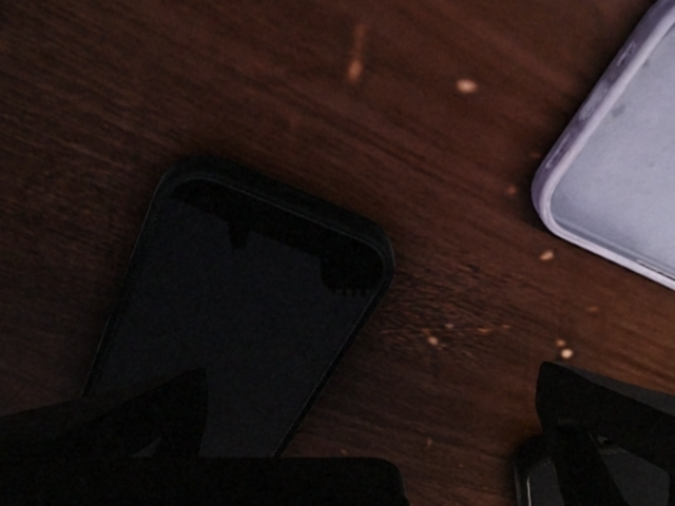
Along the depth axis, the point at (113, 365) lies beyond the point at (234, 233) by 1.1 inches.
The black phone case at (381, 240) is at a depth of 7.5 inches.
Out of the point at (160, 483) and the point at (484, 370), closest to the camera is the point at (160, 483).
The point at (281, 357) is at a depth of 8.5 inches.
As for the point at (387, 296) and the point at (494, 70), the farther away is the point at (387, 296).
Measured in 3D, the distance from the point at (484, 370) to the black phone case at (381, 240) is 3.0 inches.
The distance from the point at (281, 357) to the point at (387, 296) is 1.7 inches.
